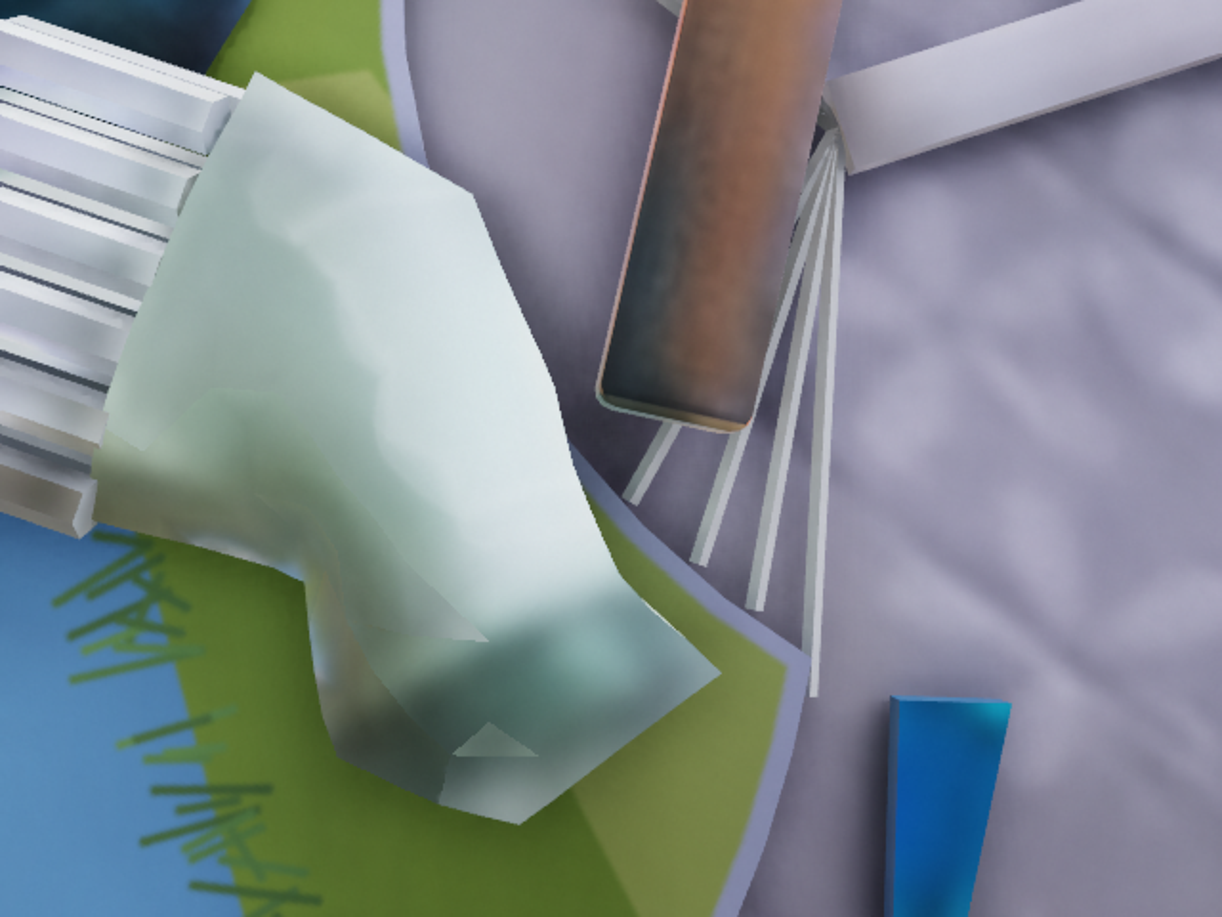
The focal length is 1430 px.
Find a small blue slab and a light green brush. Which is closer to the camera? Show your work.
Small blue slab: pixel (955, 803), depth ≈ 16.9 cm
Light green brush: pixel (386, 463), depth ≈ 14.0 cm
Compare the depths: 14.0 < 16.9
Answer: light green brush
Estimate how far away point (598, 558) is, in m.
0.139
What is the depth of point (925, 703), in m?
0.169
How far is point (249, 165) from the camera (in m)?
0.152
